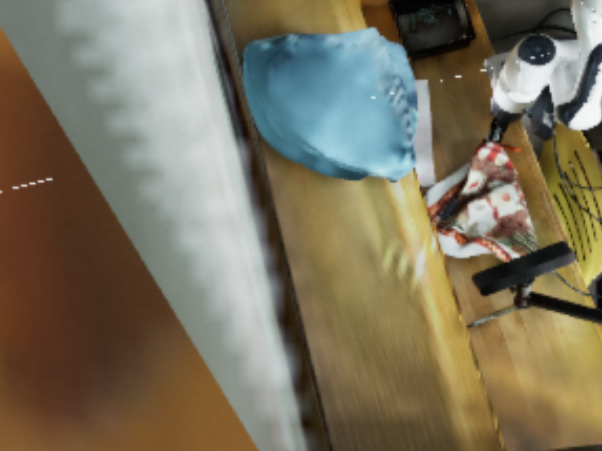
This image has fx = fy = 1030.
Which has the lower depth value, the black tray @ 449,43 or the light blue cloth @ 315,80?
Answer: light blue cloth
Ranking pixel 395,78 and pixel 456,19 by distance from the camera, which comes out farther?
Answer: pixel 456,19
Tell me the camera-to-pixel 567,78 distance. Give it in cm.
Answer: 193
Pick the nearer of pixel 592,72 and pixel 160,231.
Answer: pixel 160,231
